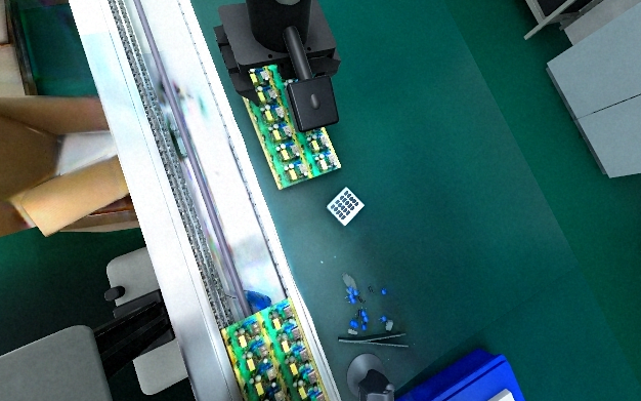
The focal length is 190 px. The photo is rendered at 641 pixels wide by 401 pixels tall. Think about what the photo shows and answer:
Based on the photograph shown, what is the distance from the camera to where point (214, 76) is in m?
0.31

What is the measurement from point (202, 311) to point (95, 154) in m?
0.81

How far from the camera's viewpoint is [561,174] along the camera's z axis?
1.27 meters

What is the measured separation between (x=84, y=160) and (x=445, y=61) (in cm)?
109.7

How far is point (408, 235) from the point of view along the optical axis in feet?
1.01

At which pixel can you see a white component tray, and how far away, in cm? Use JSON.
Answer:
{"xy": [338, 205], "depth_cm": 29.0}

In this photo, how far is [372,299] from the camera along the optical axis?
28.5 centimetres

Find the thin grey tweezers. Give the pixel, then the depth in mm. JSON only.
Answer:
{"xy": [375, 339], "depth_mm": 273}

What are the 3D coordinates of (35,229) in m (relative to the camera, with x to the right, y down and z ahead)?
(-1.158, 0.116, 0.808)

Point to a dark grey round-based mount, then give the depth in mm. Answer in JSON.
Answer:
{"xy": [369, 377], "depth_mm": 247}

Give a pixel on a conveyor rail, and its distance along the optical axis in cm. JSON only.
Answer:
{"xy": [170, 265], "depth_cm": 26.3}

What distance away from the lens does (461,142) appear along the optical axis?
0.35 metres

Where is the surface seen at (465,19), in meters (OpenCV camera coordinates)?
(1.030, -1.282, 1.350)

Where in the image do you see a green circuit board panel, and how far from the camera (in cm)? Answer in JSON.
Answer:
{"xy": [260, 341], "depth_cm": 26.8}

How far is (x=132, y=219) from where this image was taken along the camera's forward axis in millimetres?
629

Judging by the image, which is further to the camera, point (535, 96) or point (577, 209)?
point (535, 96)

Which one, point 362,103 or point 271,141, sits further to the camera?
point 362,103

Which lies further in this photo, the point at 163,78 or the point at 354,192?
the point at 163,78

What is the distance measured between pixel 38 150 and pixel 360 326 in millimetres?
1042

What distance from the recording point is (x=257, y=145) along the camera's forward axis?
0.29 metres

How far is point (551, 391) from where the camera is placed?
1.010ft

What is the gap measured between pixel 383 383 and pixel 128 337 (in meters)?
0.58
